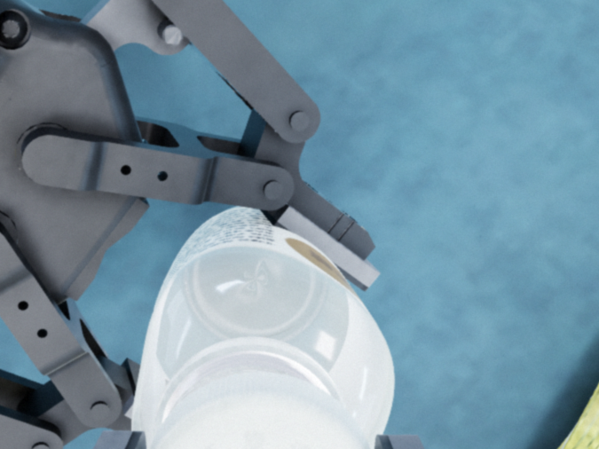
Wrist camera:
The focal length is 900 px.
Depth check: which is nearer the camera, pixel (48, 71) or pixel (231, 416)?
pixel (231, 416)

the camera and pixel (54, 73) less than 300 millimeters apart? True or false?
true

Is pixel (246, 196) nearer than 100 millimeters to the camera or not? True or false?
false

